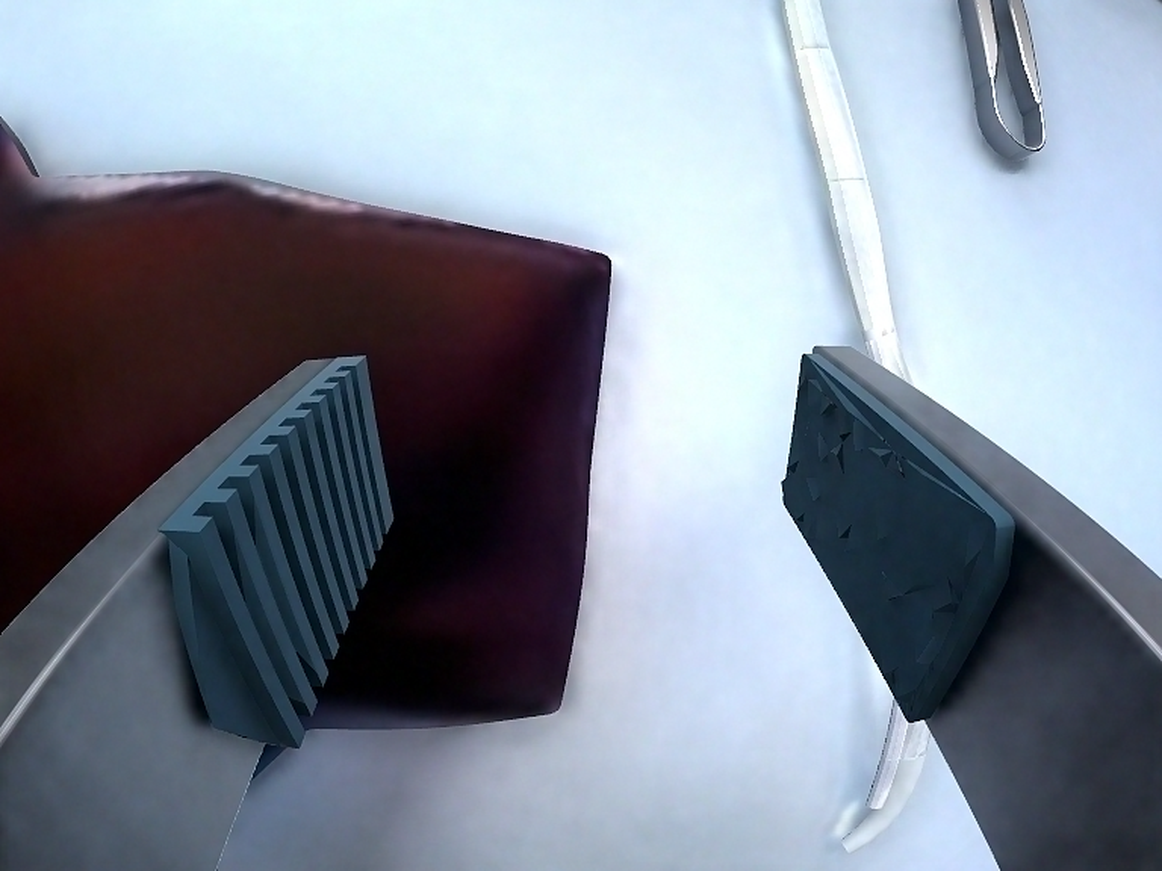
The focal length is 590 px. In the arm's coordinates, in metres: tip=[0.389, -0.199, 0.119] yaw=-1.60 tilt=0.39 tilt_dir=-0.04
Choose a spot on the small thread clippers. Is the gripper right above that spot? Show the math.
Small thread clippers: at (1034, 139)
Going straight down, the gripper lands at: (576, 429)
Error right in the picture ≈ 0.131 m
Error up in the picture ≈ 0.079 m
Picture right, in the arm's axes = (cos(yaw), sin(yaw)) = (cos(-1.60), sin(-1.60)) = (-0.029, -1.000)
Picture up, in the arm's axes = (-sin(yaw), cos(yaw)) = (1.000, -0.029)
Move = error right × picture right + error up × picture up = 0.131 × (-0.029, -1.000) + 0.079 × (1.000, -0.029) = (0.075, -0.133) m
Target = tip + move = (0.389, -0.199) + (0.075, -0.133) = (0.464, -0.332) m
Distance to move = √(0.075² + (-0.133)²) = 0.153 m
Lined up (within 0.02 m)? 0.153 ≥ 0.02, so no
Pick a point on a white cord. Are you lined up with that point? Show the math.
White cord: at (866, 289)
Going straight down, the gripper lands at: (576, 429)
Error right in the picture ≈ 0.064 m
Error up in the picture ≈ 0.029 m
Picture right, in the arm's axes = (cos(yaw), sin(yaw)) = (cos(-1.60), sin(-1.60)) = (-0.029, -1.000)
Picture up, in the arm's axes = (-sin(yaw), cos(yaw)) = (1.000, -0.029)
Move = error right × picture right + error up × picture up = 0.064 × (-0.029, -1.000) + 0.029 × (1.000, -0.029) = (0.027, -0.065) m
Target = tip + move = (0.389, -0.199) + (0.027, -0.065) = (0.416, -0.264) m
Distance to move = √(0.027² + (-0.065)²) = 0.070 m
Lined up (within 0.02 m)? 0.070 ≥ 0.02, so no
